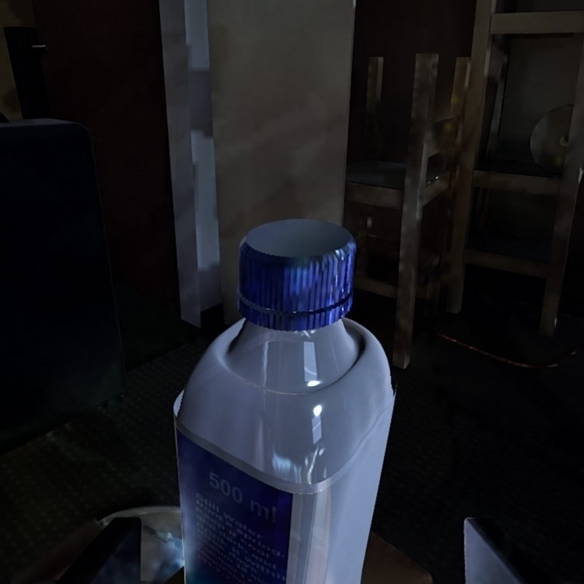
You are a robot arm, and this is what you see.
How far does the camera sit from pixel column 192, row 256?
Answer: About 169 centimetres.
How far is the wooden seat at pixel column 408, row 191 from where the picture was taken?
Answer: About 139 centimetres.
Pick the farther one: pixel column 178, row 169 or pixel column 209, row 497.
Answer: Pixel column 178, row 169.
I need the actual distance from pixel column 554, row 159 to pixel column 209, row 497, not the on-screen one.
Answer: About 189 centimetres.
Pixel column 554, row 159 closer than 400 centimetres to the lens?
Answer: Yes.
